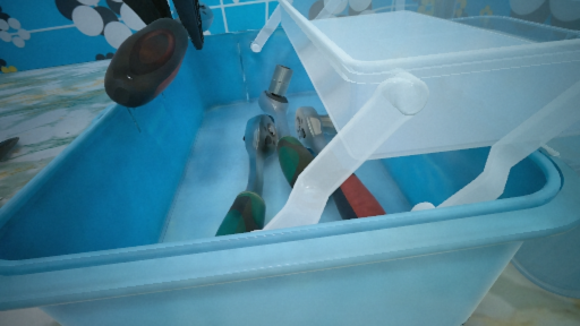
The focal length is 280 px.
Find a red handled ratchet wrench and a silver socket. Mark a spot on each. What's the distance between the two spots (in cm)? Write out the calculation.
Red handled ratchet wrench: at (143, 67), depth ≈ 11.3 cm
Silver socket: at (283, 79), depth ≈ 25.0 cm
Difference in the image plane ≈ 6.4 cm
Depth difference = 25.0 - 11.3 = 13.7 cm
Distance = √(difference in the image plane² + depth difference²) = √(6.4² + 13.7²) = 15.1 cm
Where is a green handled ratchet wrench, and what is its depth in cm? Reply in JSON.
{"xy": [246, 206], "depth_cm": 13.4}
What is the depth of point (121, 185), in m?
0.128
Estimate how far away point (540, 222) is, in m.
0.061
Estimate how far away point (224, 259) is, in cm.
5.9
